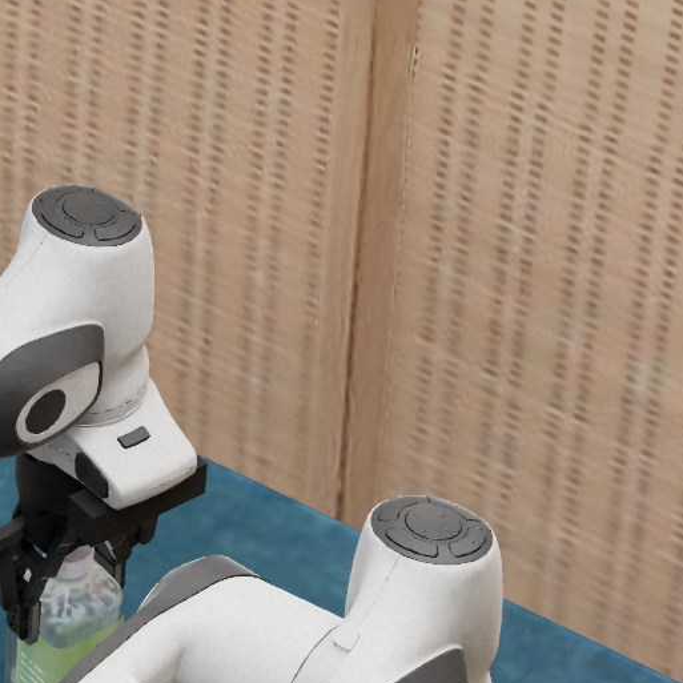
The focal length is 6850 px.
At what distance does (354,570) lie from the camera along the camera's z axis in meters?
3.81

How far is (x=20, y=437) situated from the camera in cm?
417.1

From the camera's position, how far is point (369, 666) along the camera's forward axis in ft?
12.28

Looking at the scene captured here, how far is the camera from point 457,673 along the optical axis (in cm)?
377.7

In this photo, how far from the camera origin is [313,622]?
376.9cm

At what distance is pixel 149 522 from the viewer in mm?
4407

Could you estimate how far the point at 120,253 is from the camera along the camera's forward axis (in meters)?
4.18
